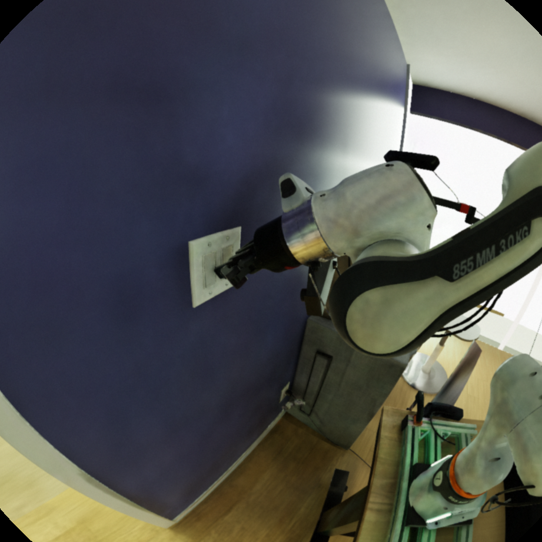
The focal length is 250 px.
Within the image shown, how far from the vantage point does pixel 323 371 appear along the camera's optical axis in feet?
3.48

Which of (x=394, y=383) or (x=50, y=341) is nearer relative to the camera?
(x=50, y=341)

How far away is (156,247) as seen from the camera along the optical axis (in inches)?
13.10

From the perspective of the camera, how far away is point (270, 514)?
792 mm

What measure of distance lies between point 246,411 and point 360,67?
1.38 meters

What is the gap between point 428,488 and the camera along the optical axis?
0.963 feet

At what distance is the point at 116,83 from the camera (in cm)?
18.9

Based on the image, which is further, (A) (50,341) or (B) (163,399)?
(B) (163,399)

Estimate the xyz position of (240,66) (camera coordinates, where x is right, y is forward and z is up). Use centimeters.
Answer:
(-5.1, 31.5, 34.2)

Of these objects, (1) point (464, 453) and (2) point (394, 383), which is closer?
(1) point (464, 453)

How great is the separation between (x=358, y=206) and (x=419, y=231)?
7.6cm

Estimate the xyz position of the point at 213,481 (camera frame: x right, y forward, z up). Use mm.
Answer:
(-277, 857, -1000)

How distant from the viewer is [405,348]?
18.2 centimetres

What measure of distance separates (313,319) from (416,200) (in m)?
0.85

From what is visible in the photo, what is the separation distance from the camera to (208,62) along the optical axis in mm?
267

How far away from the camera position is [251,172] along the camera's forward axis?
44.4 centimetres

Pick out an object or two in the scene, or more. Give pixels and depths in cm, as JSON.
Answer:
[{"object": "light switch", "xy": [216, 245], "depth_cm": 43.0}]

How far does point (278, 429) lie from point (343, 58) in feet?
5.83
